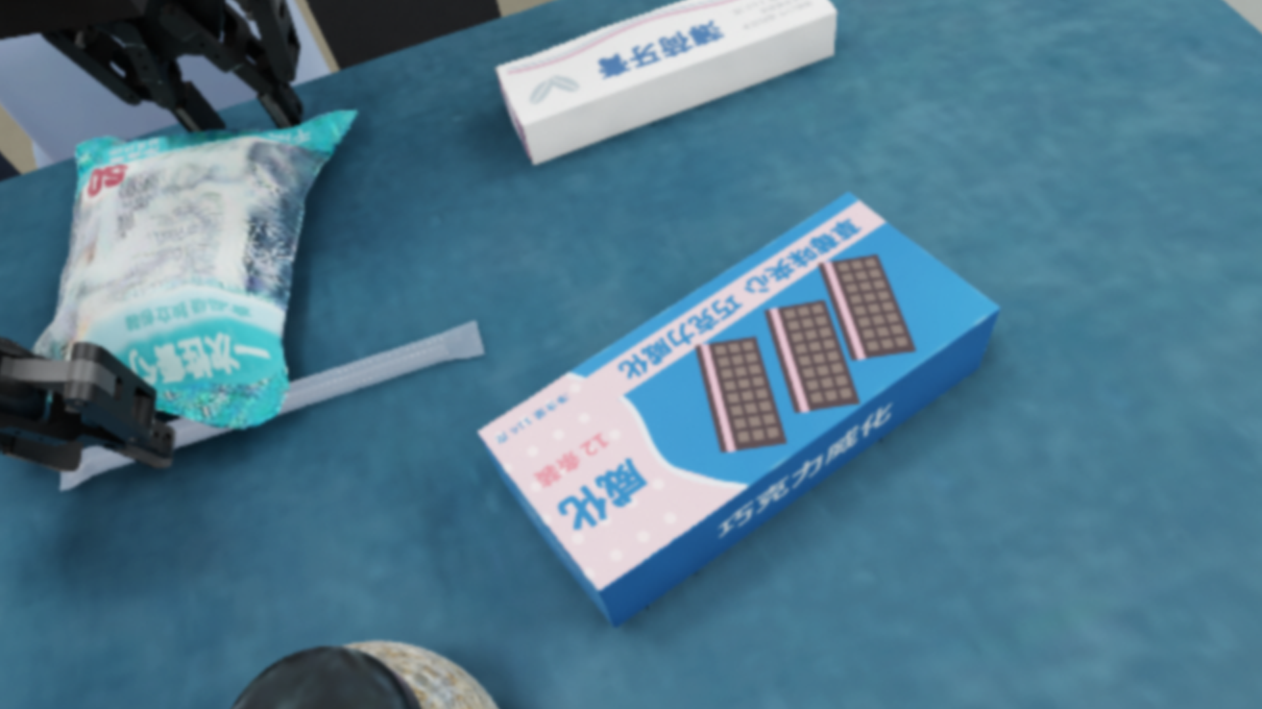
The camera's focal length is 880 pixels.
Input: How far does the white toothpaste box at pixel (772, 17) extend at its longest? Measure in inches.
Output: Approximately 8 inches
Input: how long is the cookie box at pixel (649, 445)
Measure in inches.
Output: Approximately 9 inches
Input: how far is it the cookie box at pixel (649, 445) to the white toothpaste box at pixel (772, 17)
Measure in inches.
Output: Approximately 12 inches
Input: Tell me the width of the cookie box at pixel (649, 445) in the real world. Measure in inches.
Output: Approximately 4 inches
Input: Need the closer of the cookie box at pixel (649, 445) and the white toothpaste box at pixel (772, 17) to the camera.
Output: The cookie box
